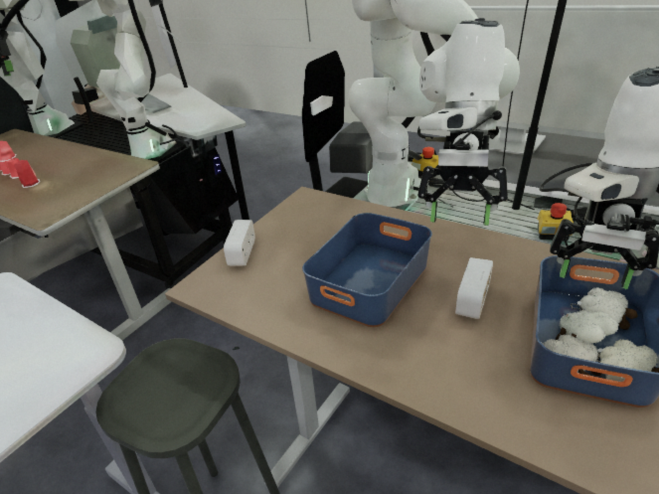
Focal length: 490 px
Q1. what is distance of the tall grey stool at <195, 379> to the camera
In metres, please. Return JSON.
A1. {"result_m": 1.160}

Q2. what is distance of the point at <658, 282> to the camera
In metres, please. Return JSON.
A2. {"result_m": 0.973}

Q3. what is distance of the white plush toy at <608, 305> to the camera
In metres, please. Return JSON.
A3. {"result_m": 0.977}

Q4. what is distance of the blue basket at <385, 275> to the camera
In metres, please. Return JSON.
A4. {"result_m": 1.154}

